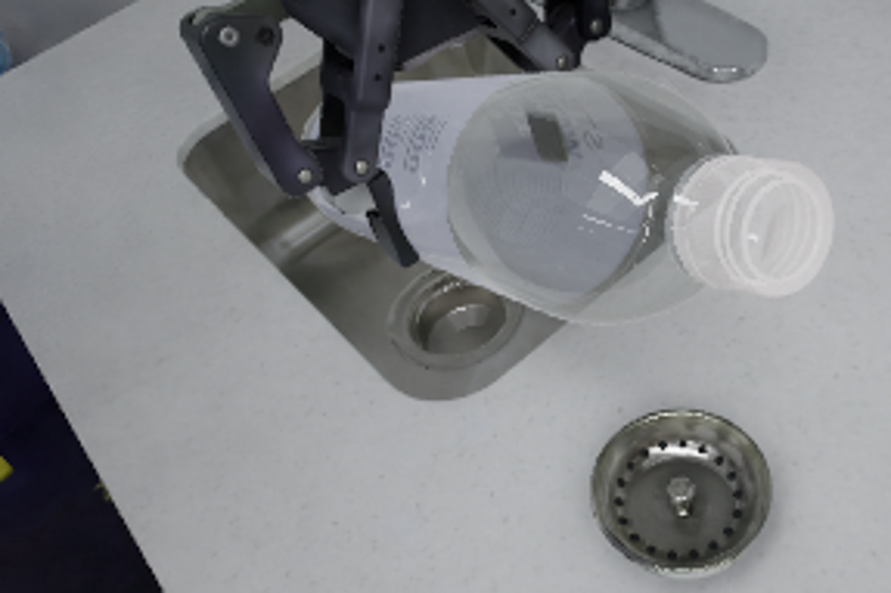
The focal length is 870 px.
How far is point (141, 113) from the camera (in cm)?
72.4
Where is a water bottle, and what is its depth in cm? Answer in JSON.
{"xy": [501, 159], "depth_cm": 23.0}
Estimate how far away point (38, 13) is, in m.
1.218
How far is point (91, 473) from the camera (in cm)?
110.9
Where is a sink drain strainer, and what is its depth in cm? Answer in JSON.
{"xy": [696, 479], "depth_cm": 40.8}
